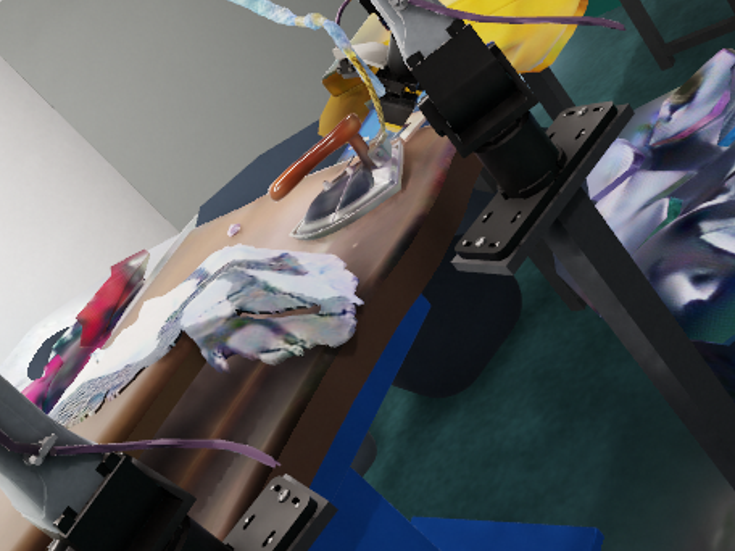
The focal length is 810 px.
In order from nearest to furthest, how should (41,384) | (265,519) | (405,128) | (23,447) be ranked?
1. (23,447)
2. (265,519)
3. (405,128)
4. (41,384)

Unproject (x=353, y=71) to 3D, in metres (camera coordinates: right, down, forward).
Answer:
(-0.020, -0.291, 1.161)

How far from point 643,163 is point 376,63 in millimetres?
507

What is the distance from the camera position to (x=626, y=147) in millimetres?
1343

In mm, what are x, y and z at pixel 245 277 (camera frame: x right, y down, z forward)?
(-138, 3, 918)

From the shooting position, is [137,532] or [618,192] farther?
[618,192]

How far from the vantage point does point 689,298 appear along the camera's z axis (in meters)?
0.995

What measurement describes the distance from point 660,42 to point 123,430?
7.124 feet

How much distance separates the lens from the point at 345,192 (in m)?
1.082

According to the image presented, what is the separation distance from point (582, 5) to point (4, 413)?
0.962 metres

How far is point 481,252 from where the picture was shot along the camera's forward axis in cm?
73.3

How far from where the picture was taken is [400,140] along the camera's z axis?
114.5 centimetres

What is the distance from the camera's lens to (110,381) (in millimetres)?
913

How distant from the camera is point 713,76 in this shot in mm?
1344

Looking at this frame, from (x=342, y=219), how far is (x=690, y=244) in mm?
444

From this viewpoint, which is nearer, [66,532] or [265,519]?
[66,532]

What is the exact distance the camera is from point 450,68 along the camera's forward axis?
2.364 feet

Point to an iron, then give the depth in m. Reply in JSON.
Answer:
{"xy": [373, 169], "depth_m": 1.083}
